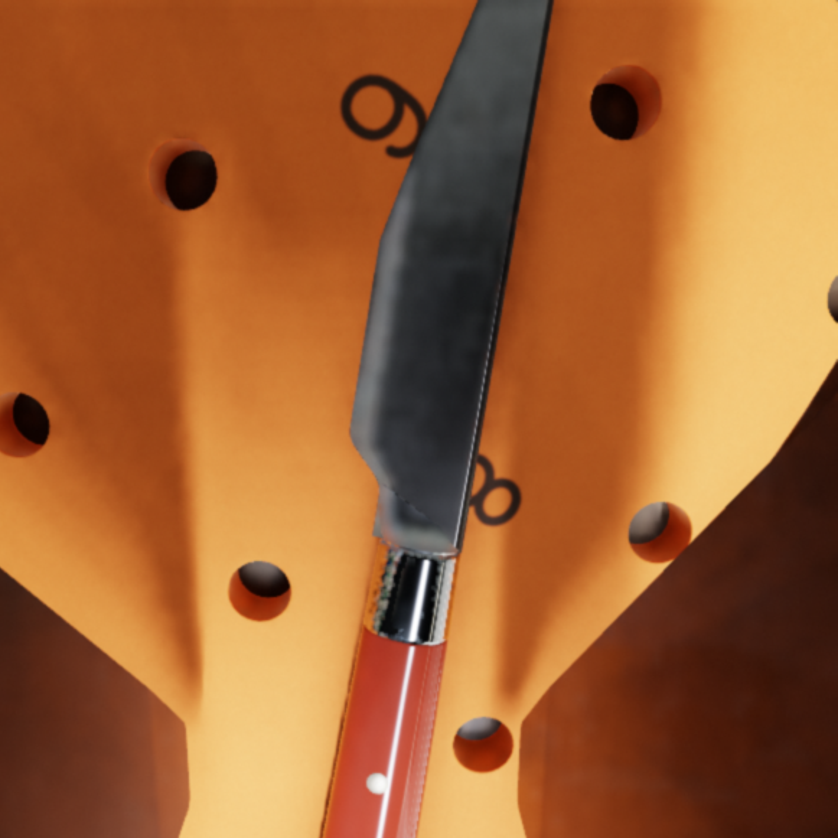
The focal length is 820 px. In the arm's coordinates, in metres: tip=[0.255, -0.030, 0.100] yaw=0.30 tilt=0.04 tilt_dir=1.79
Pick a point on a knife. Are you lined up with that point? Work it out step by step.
Knife: at (475, 179)
Spot straight below the gripper: (355, 726)
Error right in the picture ≈ 0.015 m
Error up in the picture ≈ 0.072 m
Picture right, in the arm's axes = (cos(yaw), sin(yaw)) = (cos(0.30), sin(0.30)) = (0.955, 0.296)
Picture up, in the arm's axes = (-sin(yaw), cos(yaw)) = (-0.296, 0.955)
Move = error right * picture right + error up * picture up = 0.015 * (0.955, 0.296) + 0.072 * (-0.296, 0.955) = (-0.007, 0.073) m
Target = tip + move = (0.255, -0.030) + (-0.007, 0.073) = (0.248, 0.043) m
Length of the move = sqrt((-0.007)^2 + 0.073^2) = 0.073 m
Lined up (within 0.02 m)? 0.073 >= 0.02, so no
